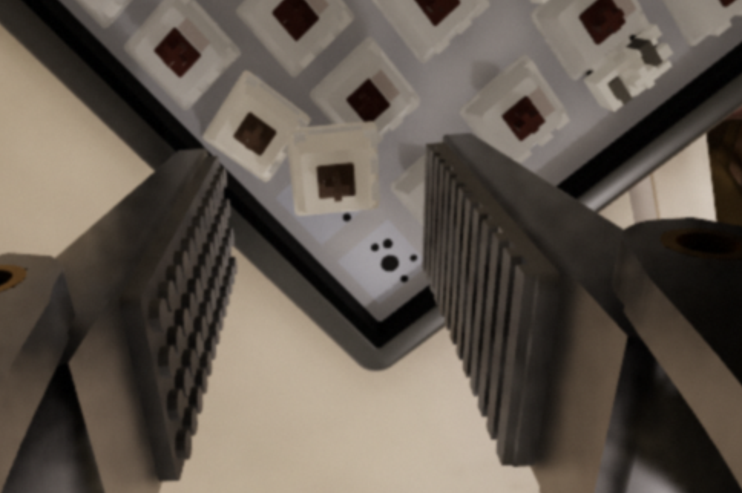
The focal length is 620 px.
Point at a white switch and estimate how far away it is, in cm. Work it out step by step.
Pixel: (348, 182)
Edge pixels: (290, 172), (378, 164)
Span in pixels = √((378 - 290)² + (172 - 164)²) = 88 px
Physical span ≈ 1.5 cm
Distance from the camera = focal length × physical span / span in pixels = 620 × 1.5 / 88 = 10.6 cm
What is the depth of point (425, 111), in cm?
11.9
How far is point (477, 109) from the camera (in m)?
0.12
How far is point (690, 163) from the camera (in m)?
0.14
